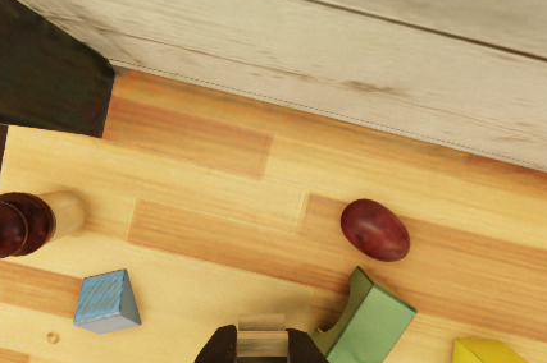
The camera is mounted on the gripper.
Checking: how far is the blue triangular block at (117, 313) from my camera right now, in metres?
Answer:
0.171
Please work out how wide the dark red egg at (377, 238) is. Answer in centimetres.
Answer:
3.2
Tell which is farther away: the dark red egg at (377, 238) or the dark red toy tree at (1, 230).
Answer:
dark red egg
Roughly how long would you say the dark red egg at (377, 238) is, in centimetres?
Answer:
4.6
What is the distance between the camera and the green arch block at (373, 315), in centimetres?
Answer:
16.2
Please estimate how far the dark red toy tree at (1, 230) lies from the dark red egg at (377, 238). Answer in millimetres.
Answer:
189
